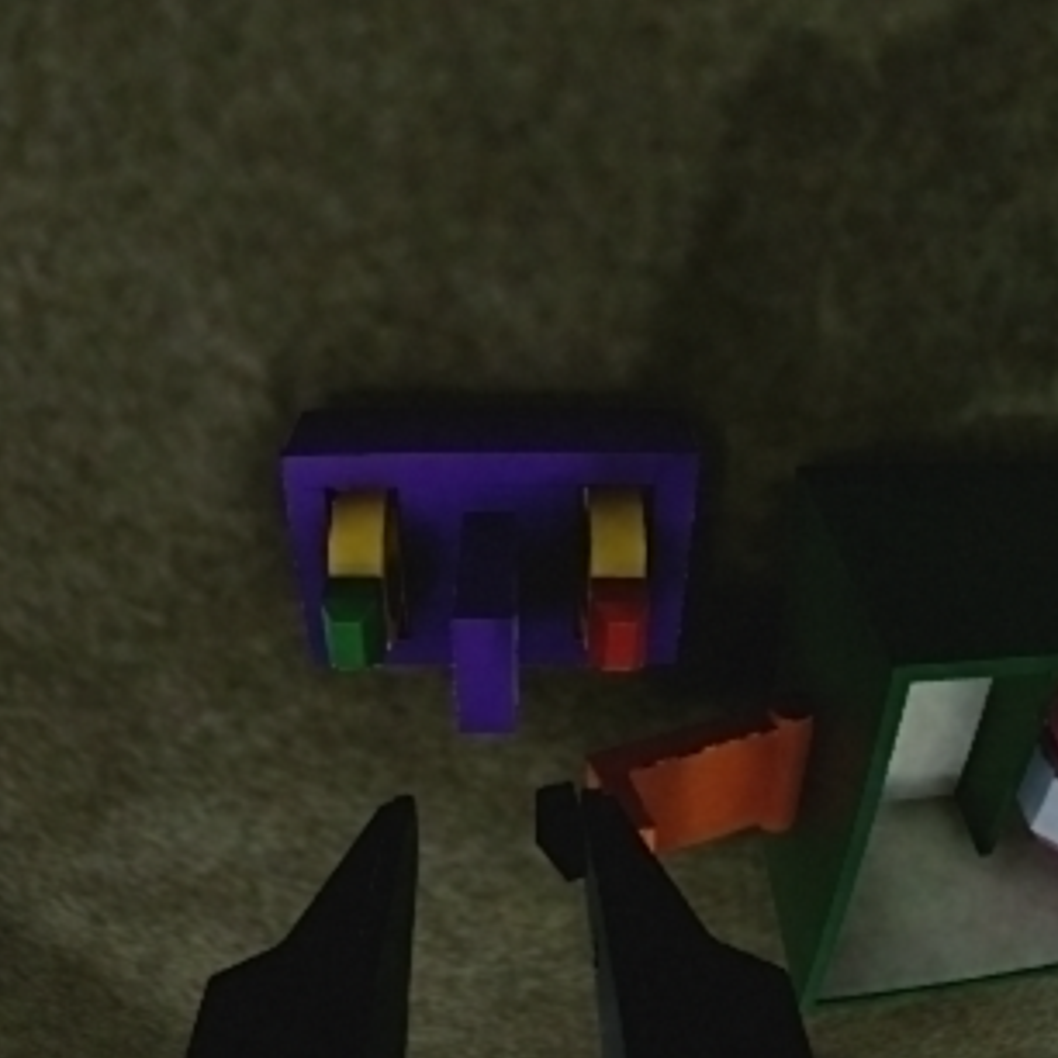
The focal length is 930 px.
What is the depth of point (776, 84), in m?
0.115
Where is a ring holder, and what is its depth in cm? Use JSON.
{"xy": [454, 516], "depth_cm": 14.0}
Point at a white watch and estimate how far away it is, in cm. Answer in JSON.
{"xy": [1052, 790], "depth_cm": 16.1}
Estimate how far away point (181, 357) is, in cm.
14.1
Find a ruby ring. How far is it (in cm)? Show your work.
Pixel: (606, 548)
Edges: (615, 488), (615, 669)
Size in pixels = 669 − 488 = 181 px
Physical size ≈ 2.7 cm
Depth = focal length × physical size ÷ size in pixels = 930 × 2.7 ÷ 181 = 13.9 cm
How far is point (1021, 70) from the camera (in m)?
0.110
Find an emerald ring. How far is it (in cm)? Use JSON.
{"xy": [350, 599], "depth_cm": 12.8}
